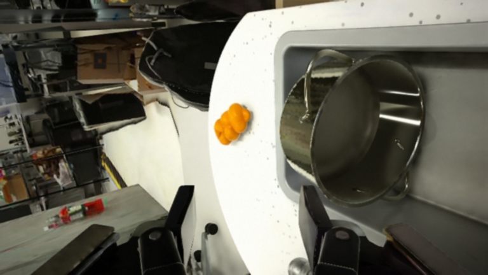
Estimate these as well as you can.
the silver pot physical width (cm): 13.6
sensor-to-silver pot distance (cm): 33.5
